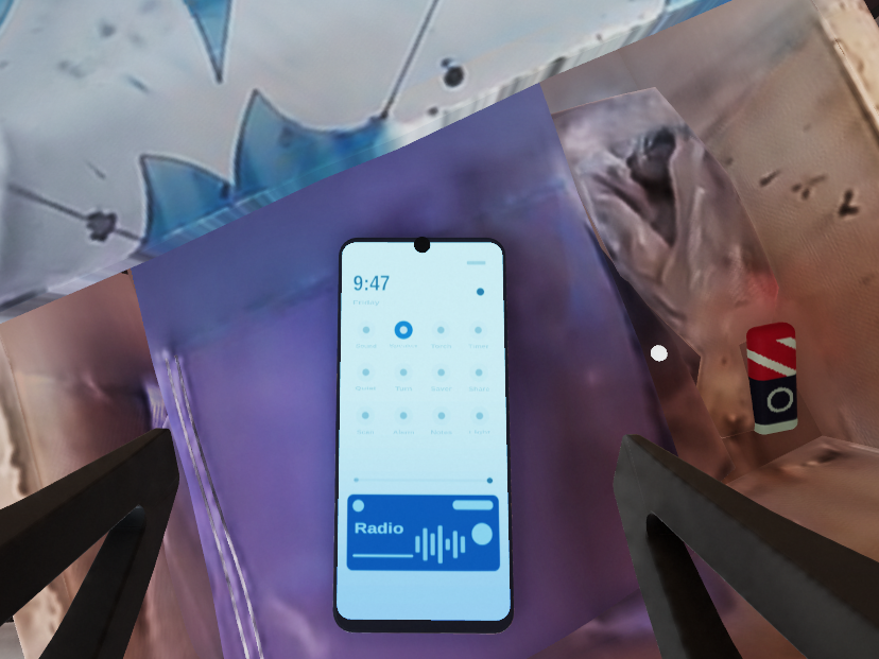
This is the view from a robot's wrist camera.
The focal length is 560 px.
Measured against the claw, the crumpled plastic bag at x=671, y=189 lies right.
Measured against the claw, point x=218, y=642 lies left.
Seen from the wrist camera, the smartphone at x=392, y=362 is offset from the fingertips by 0.3 cm to the left.
The approach-axis offset between the TCP and the crumpled plastic bag is 16.9 cm.
The camera sees the smartphone at a depth of 23.0 cm.
The forward distance from the fingertips along the gripper's pointing direction to point x=218, y=642 is 6.6 cm.
The distance from the fingertips to point x=396, y=292 is 12.5 cm.
